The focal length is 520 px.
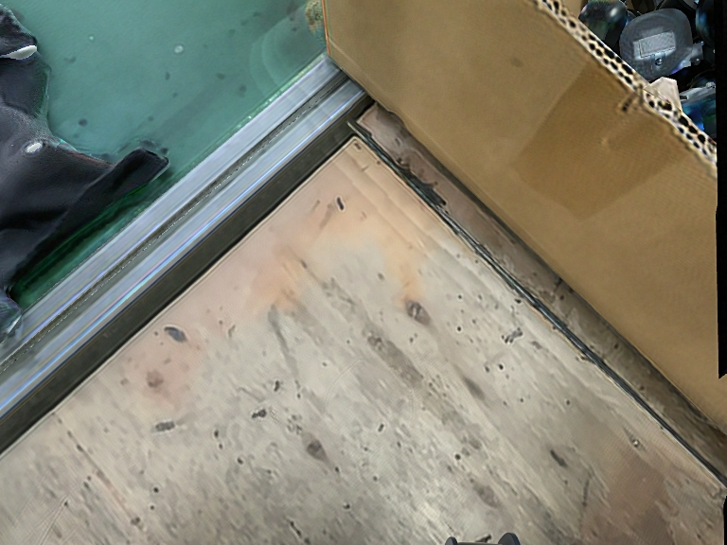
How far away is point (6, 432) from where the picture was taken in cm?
31.8

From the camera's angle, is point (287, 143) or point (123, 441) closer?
point (123, 441)

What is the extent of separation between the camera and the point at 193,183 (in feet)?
1.130

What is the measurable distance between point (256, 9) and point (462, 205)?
0.232 metres

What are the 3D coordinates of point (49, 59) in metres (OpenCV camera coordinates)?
(-0.242, -0.165, 0.399)

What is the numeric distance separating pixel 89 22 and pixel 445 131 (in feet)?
1.002

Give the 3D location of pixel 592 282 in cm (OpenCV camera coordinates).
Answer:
(13.3, 0.6, 30.0)

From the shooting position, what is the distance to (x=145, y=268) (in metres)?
0.329

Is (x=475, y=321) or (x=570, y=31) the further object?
(x=475, y=321)

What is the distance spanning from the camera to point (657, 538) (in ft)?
0.991

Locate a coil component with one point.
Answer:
(671, 44)

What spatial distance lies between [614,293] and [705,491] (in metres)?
0.137

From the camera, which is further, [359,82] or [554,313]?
[359,82]

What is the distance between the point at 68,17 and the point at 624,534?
0.535 meters

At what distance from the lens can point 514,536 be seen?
0.562 ft

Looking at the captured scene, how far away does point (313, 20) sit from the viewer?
408mm

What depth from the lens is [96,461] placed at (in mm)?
314

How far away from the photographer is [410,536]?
0.303 meters
